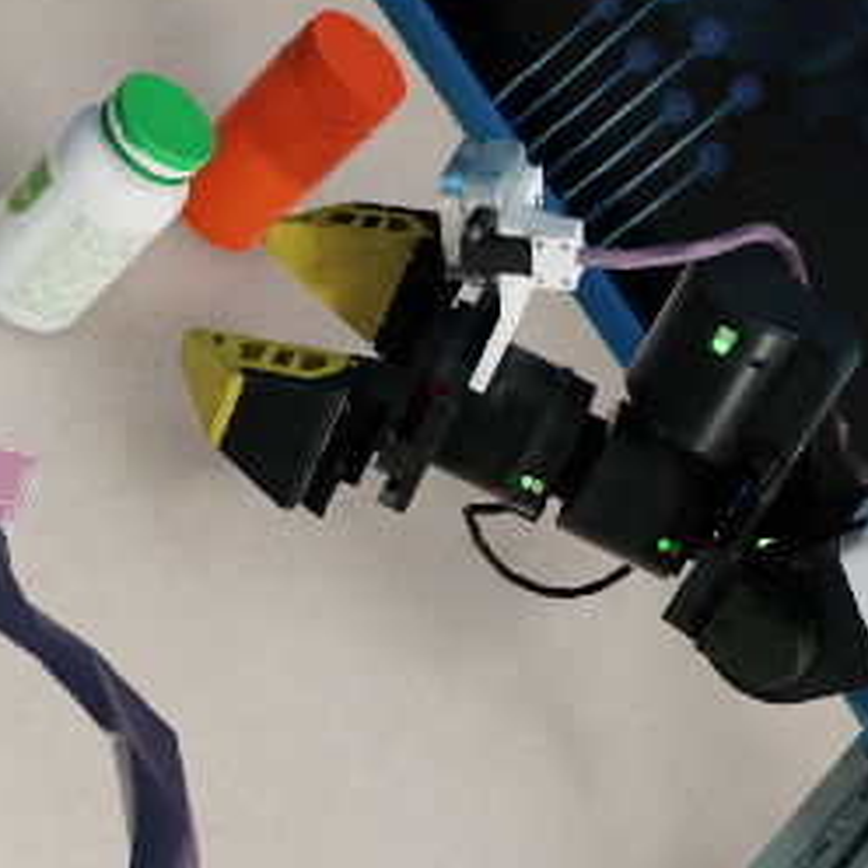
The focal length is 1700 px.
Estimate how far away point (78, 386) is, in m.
0.667
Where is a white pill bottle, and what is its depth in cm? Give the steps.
Location: (57, 274)
Endpoints: (42, 154), (139, 251)
Apparent size = √((139 − 42)² + (251 − 154)²) = 137 px
Physical size ≈ 4.8 cm
Depth = focal length × physical size ÷ apparent size = 1700 × 4.8 ÷ 137 = 59.6 cm
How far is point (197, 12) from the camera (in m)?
0.850
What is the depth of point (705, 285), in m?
0.600
